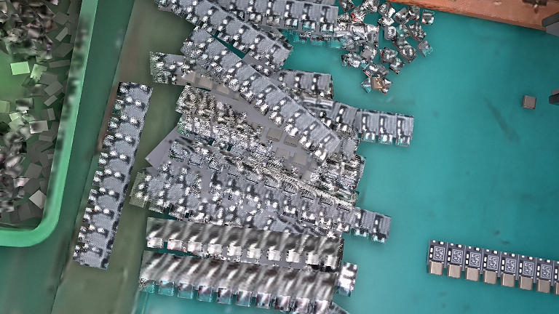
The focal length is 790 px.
How far is the component strip at (396, 122) from me, looking through this camera?
Answer: Close to 0.473 metres.
At what distance from the camera does the point at (49, 195) appear?
Answer: The camera is 0.425 metres from the point at (49, 195).
Give me the depth of the point at (383, 75).
Answer: Estimated at 0.479 metres.
Distance of the point at (172, 4) from the lens?
Answer: 0.472 metres, roughly.
